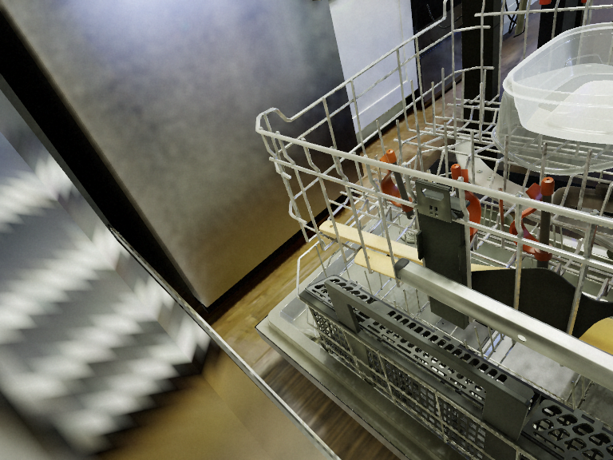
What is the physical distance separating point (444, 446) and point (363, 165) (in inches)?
48.44

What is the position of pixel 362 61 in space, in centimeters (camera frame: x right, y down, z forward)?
(22.1, -66.0, 154.0)

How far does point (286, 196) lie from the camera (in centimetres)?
123.5

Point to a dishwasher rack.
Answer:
(442,251)

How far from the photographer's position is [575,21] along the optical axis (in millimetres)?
1419

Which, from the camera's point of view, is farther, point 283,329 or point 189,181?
point 189,181

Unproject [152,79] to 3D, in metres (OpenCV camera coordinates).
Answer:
(-0.335, -0.328, 0.855)

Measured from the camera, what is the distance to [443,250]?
1.140ft

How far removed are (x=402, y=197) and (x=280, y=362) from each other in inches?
27.03

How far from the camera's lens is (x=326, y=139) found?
50.04 inches

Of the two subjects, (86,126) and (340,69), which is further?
(340,69)

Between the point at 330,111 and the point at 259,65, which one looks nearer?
the point at 259,65

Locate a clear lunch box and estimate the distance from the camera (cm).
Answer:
(570, 60), 48.8 cm

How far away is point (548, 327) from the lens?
275 millimetres

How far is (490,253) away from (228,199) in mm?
684

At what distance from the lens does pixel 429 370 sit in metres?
0.507

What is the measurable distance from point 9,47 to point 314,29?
2.456 ft

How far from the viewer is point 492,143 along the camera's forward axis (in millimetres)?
584

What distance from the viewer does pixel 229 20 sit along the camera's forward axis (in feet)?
3.048

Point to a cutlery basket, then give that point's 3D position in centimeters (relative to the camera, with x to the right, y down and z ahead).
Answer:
(512, 416), at (20.9, 18.9, 39.7)
